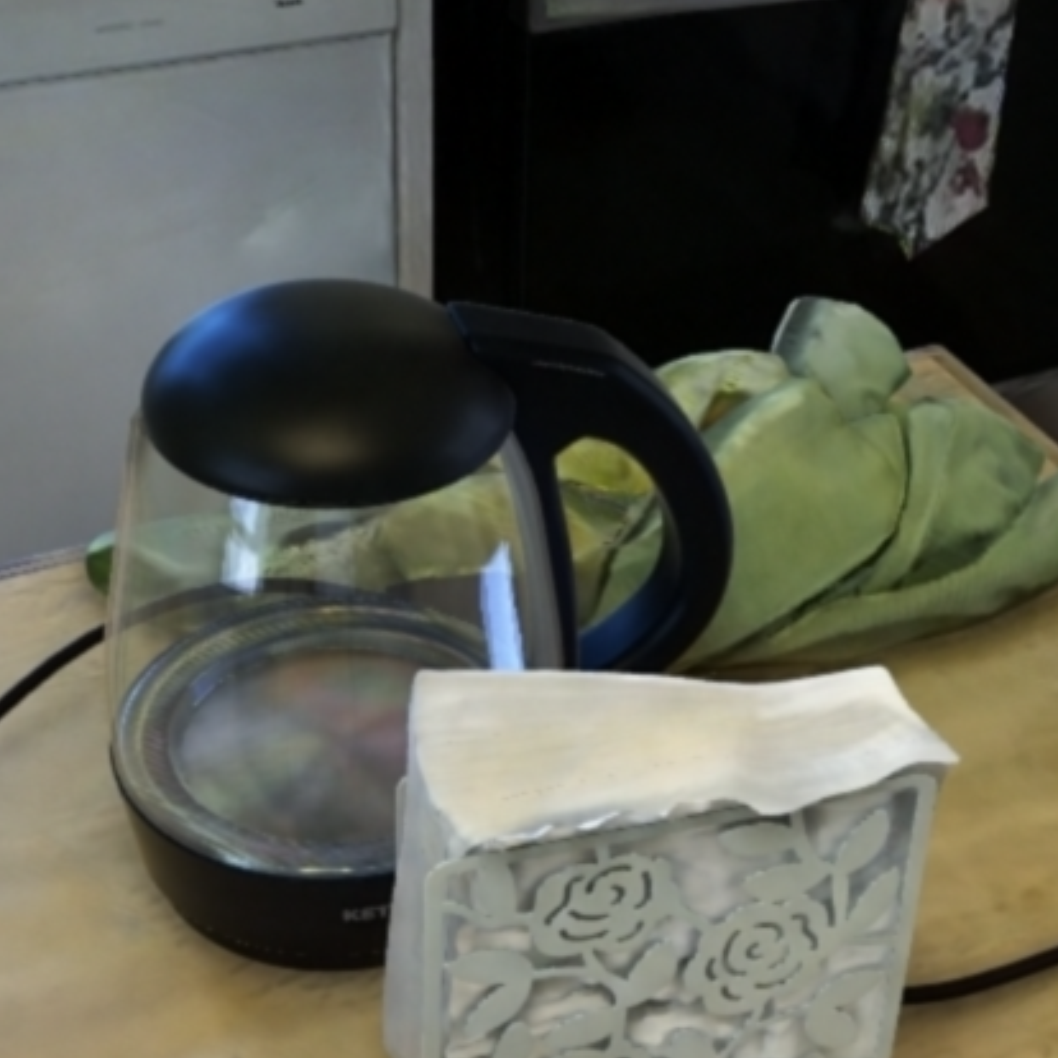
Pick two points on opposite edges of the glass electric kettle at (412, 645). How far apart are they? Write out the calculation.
Physical size ≈ 22.4 cm
Opposite edges: (376, 953), (453, 302)
Apparent size = √((453 − 376)² + (953 − 302)²) = 656 px
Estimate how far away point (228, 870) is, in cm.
76.2
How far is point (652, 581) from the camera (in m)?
0.85
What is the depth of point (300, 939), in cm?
78.3
